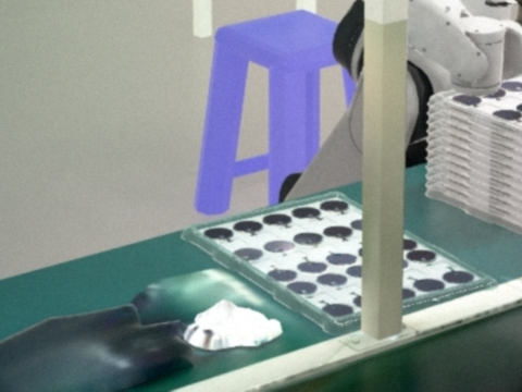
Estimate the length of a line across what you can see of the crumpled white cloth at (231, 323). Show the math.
Actual span ≈ 11.6 cm
Edges: (187, 328), (274, 319)
Span in pixels = √((274 − 187)² + (328 − 319)²) = 87 px
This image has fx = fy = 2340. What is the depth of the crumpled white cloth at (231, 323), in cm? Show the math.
Depth = focal length × actual span ÷ span in pixels = 2340 × 11.6 ÷ 87 = 312.0 cm
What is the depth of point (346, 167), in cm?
398.5
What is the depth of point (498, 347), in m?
3.11
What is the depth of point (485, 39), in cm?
330.4
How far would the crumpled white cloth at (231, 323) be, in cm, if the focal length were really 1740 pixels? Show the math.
Depth = focal length × actual span ÷ span in pixels = 1740 × 11.6 ÷ 87 = 232.0 cm
